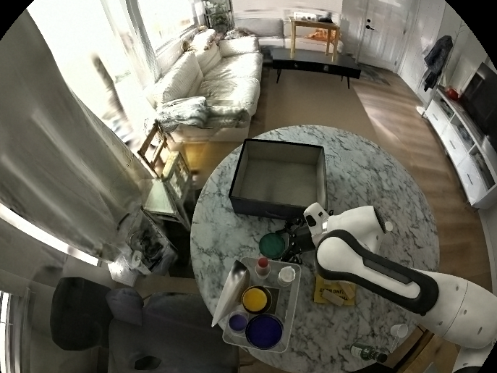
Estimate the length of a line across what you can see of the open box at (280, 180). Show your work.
Actual span ≈ 31.1 cm
Edges: (234, 174), (326, 186)
Apparent span = √((326 − 234)² + (186 − 174)²) = 93 px
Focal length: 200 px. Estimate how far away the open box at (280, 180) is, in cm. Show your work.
Distance = focal length × actual span / apparent span = 200 × 31.1 / 93 = 66.9 cm
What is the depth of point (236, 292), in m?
0.40
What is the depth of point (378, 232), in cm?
35.4
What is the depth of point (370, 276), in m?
0.26
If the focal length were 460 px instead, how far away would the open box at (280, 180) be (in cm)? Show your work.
Distance = focal length × actual span / apparent span = 460 × 31.1 / 93 = 153.8 cm
